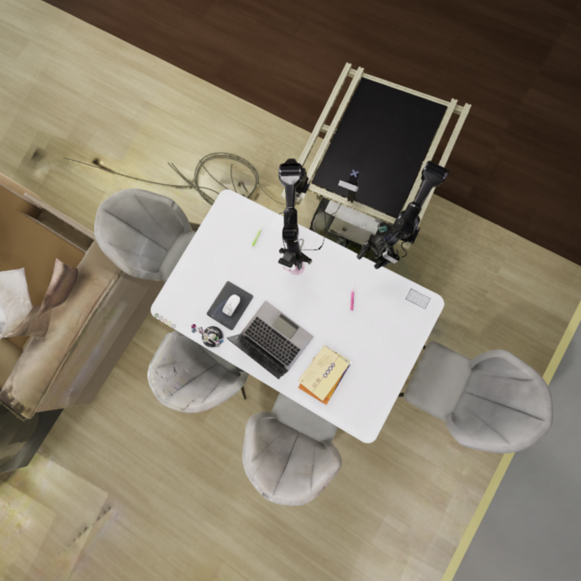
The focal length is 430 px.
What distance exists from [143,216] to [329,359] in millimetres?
1241

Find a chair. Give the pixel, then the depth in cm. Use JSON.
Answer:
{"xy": [300, 467], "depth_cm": 202.9}

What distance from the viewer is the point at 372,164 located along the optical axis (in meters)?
2.25

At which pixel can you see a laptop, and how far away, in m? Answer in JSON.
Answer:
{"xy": [263, 335], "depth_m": 2.092}

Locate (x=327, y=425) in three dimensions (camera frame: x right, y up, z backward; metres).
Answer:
(0.189, -0.701, -2.280)

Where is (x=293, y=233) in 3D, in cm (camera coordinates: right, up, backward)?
(1.2, 23.8, -179.2)

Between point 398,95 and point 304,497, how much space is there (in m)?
2.02

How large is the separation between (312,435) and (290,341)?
0.56 metres

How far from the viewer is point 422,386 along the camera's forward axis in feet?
7.46

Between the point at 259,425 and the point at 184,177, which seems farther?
the point at 184,177

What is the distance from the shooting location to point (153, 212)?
2.32 m

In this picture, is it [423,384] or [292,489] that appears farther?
[423,384]

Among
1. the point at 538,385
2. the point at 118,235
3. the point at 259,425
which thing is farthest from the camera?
the point at 118,235

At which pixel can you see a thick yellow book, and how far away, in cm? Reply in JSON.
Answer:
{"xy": [319, 385], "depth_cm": 197.9}

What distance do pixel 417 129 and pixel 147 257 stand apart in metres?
1.61

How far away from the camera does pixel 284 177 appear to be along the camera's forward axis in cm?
179.2

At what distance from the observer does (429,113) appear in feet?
7.44

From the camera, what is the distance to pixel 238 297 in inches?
83.67

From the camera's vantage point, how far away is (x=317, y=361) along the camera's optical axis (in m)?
2.00

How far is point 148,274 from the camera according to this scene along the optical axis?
7.708ft
